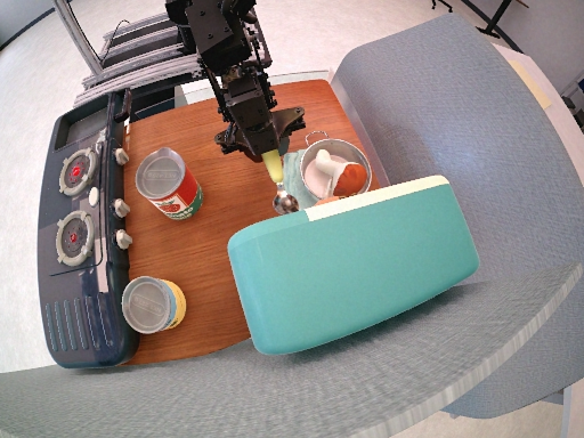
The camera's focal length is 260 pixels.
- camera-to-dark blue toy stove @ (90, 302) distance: 24.8 centimeters
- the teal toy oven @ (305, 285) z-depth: 17.1 centimeters
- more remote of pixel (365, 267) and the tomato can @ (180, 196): The tomato can @ (180, 196)
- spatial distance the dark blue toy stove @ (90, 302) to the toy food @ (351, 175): 38.1 centimeters
